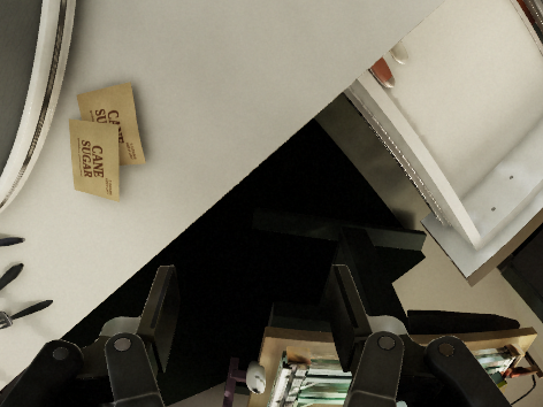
Camera-to-brown sachet @ [98, 102] range (m)? No need to be exact. Return JSON.
Answer:
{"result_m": 0.22}
Camera-to-open drawer @ [469, 130] range (m)? No need to be exact. Return JSON.
Answer:
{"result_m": 0.38}
Camera-to-surface at [277, 89] range (m)? No need to be exact. Return JSON.
Answer:
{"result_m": 0.22}
Camera-to-surface at [300, 60] range (m)? No need to be exact. Return JSON.
Answer:
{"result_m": 0.21}
Camera-to-surface at [29, 74] range (m)? No need to be exact. Return JSON.
Answer:
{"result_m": 0.19}
Camera-to-surface at [89, 381] range (m)? No need to be exact. Return JSON.
Answer:
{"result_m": 0.08}
Estimate the distance from the camera to the surface at [157, 343]. Measure in m. No need to be exact. Return JSON.
Answer:
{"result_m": 0.09}
